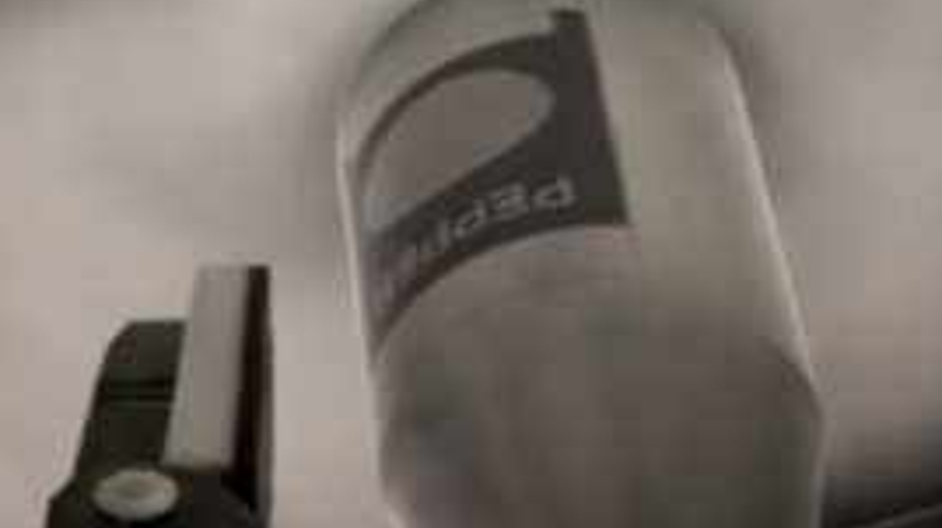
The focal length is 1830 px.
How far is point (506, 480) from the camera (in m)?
0.143
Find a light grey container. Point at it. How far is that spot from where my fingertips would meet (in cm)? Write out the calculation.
Where the fingertips would meet: at (632, 331), depth: about 16.9 cm
Light grey container: at (583, 127), depth: about 16.7 cm
Forward = object depth - fingertip depth = 16.7 - 16.9 = -0.2 cm
Right of the fingertips: about -0.5 cm
Down from the fingertips: about -1.9 cm
Straight-line distance = sqrt(forward^2 + right^2 + down^2) = sqrt((-0.2)^2 + (-0.5)^2 + (-1.9)^2) = 2.0 cm
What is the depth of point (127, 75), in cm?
19.7
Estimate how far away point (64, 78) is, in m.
0.197
